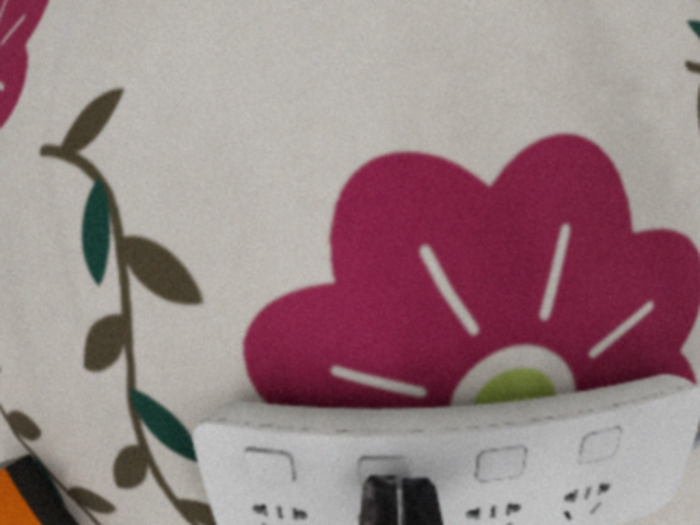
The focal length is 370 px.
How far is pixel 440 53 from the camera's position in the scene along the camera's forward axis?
128 mm

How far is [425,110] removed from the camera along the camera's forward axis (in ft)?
0.432

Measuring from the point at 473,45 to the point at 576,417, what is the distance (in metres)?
0.152

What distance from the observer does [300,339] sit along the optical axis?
0.145m

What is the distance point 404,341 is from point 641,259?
4.37 inches

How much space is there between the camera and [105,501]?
0.170 meters

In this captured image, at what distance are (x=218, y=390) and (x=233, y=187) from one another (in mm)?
88

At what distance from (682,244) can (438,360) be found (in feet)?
0.418

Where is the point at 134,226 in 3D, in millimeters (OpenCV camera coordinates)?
(-99, -15, 149)

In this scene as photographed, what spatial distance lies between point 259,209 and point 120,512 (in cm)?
21.9

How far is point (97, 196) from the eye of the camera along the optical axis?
15.0cm

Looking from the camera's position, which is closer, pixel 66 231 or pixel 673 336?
pixel 673 336

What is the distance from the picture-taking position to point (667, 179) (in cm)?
11.8

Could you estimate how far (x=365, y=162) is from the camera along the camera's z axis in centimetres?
13.5

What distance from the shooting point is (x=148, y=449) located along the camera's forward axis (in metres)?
0.160

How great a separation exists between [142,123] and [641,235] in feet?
0.759

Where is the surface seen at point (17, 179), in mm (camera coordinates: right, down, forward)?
(-206, -44, 159)

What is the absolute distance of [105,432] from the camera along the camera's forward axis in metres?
0.163

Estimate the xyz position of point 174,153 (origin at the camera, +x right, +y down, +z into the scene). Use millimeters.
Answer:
(-78, -46, 144)

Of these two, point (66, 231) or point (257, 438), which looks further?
point (66, 231)

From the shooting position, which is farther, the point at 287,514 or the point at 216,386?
the point at 216,386
